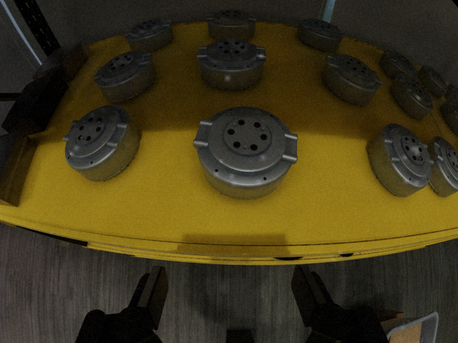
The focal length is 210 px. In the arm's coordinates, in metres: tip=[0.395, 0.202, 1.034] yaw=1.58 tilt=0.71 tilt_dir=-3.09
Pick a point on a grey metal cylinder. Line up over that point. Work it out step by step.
Grey metal cylinder: pixel (242, 144)
Going straight down, the gripper lands at: (229, 267)
Gap right in the picture ~ 0.012 m
Gap up in the picture ~ 0.105 m
Picture right, in the arm's axes = (cos(yaw), sin(yaw)) = (cos(1.58), sin(1.58)) = (-0.009, 1.000)
Picture up, in the arm's axes = (-sin(yaw), cos(yaw)) = (-1.000, -0.009)
Move = gap right * picture right + gap up * picture up = 0.012 * (-0.009, 1.000) + 0.105 * (-1.000, -0.009) = (-0.105, 0.011) m
Goal = tip + move = (0.395, 0.202) + (-0.105, 0.011) = (0.290, 0.213) m
Distance to move = sqrt((-0.105)**2 + 0.011**2) = 0.106 m
Lined up before moving (within 0.02 m)? 0.106 >= 0.02, so no
